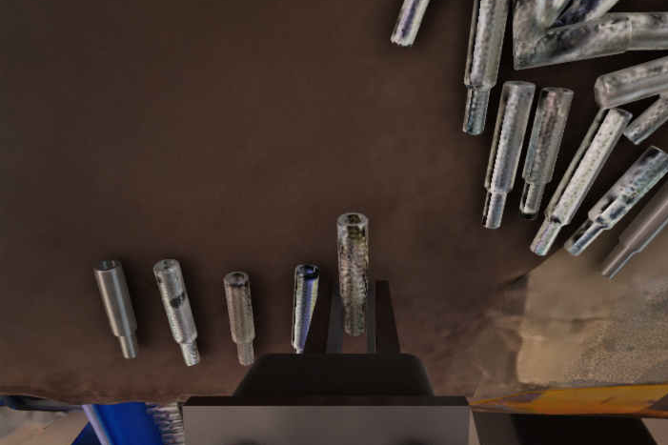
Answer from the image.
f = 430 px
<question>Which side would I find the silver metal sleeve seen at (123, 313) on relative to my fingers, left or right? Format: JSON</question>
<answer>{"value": "left"}</answer>
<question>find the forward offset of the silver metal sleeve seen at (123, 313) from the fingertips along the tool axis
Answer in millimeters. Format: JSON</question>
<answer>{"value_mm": 15}</answer>
